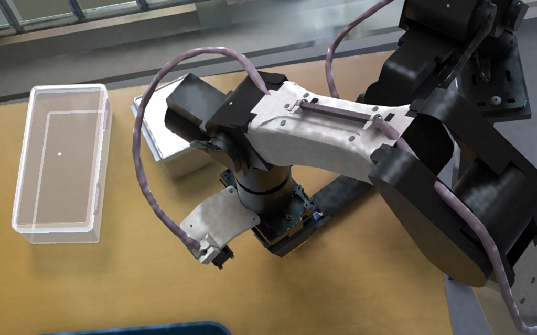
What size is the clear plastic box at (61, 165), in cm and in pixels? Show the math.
True size ≈ 19.4 cm
Edge pixels: (53, 243), (70, 84)
Size in pixels = √((70 − 53)² + (243 − 84)²) = 160 px
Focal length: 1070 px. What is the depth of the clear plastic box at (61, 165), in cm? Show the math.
Distance from the camera = focal length × true size ÷ size in pixels = 1070 × 19.4 ÷ 160 = 129.7 cm
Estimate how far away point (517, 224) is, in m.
0.80
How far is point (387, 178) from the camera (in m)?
0.77
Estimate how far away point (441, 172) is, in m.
2.08
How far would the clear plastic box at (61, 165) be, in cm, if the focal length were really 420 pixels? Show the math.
Distance from the camera = focal length × true size ÷ size in pixels = 420 × 19.4 ÷ 160 = 50.9 cm
